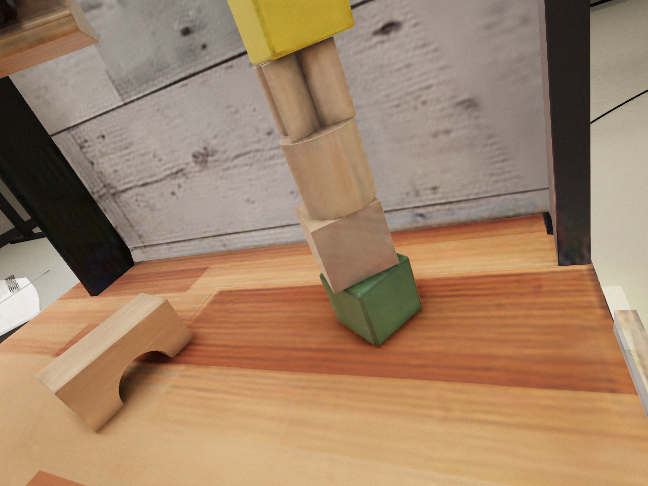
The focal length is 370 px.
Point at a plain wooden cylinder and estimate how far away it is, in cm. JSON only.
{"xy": [341, 158], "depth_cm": 12.6}
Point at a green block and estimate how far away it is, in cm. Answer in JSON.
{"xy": [373, 308], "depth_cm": 14.8}
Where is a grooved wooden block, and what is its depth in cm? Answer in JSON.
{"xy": [308, 73], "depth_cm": 12.0}
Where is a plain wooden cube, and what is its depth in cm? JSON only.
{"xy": [348, 238], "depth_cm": 13.9}
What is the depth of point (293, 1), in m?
0.104
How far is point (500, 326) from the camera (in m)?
0.144
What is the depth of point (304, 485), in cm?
11.9
